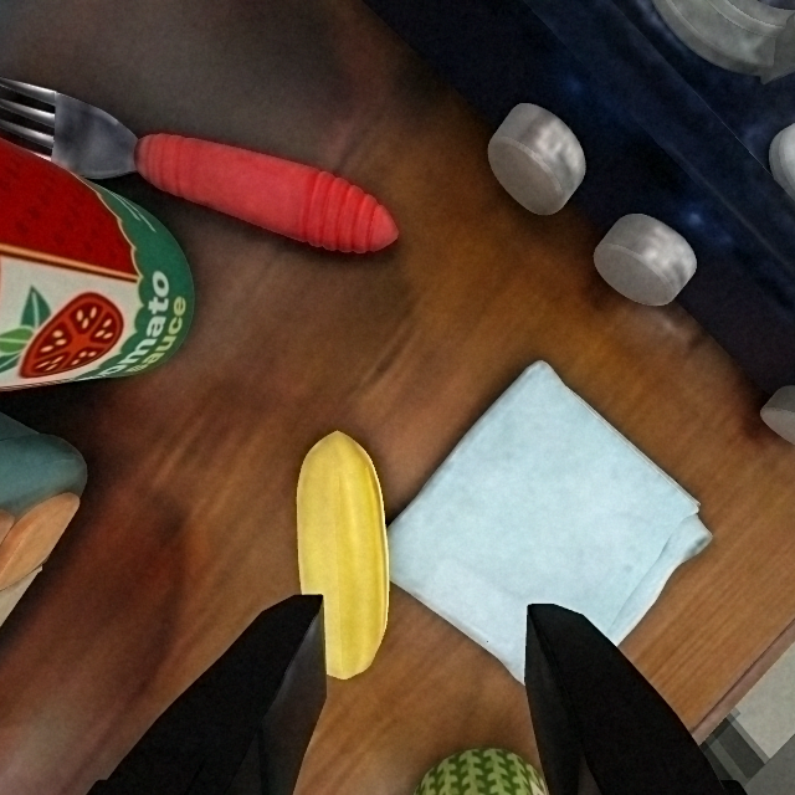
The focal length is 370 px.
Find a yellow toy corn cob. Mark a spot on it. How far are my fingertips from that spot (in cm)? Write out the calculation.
Where the fingertips would meet: at (424, 633), depth ≈ 8.8 cm
Yellow toy corn cob: at (332, 497), depth ≈ 11.7 cm
Ahead = object depth - fingertip depth = 11.7 - 8.8 = 2.9 cm
Right of the fingertips ≈ -3.0 cm
Down from the fingertips ≈ -2.5 cm
Straight-line distance = √(ahead² + right² + down²) = √(2.9² + (-3.0)² + (-2.5)²) = 4.9 cm
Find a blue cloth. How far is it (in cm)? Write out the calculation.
Position in the image: (608, 504)
Edges: (461, 631), (629, 441)
Size in pixels = √((629 - 461)² + (631 - 441)²) = 254 px
Real size ≈ 10.2 cm
Depth = focal length · real size / size in pixels = 370 · 10.2 / 254 = 14.9 cm
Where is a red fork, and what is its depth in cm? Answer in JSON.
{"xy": [333, 215], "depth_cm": 11.6}
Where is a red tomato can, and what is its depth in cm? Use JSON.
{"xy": [88, 277], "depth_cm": 8.8}
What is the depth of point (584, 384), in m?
0.147
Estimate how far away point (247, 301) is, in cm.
13.3
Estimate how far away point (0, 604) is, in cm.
13.0
